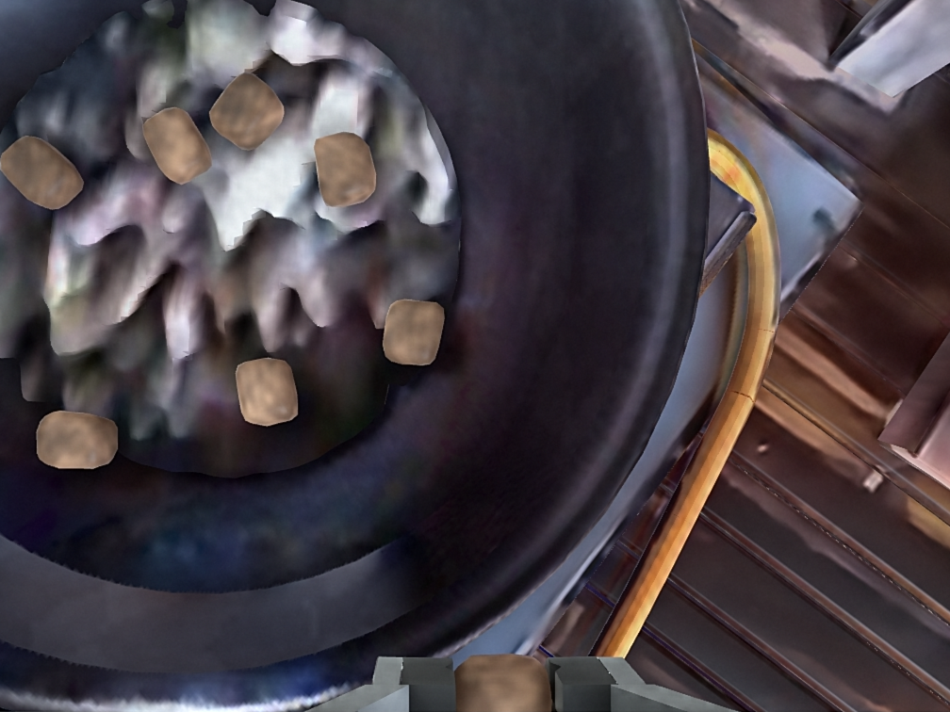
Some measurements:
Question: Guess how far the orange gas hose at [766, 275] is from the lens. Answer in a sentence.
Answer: The camera is 35.1 cm from the orange gas hose at [766, 275].

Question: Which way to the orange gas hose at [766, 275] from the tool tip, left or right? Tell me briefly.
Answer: Right, I think.

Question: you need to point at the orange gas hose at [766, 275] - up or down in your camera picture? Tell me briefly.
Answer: Should be up.

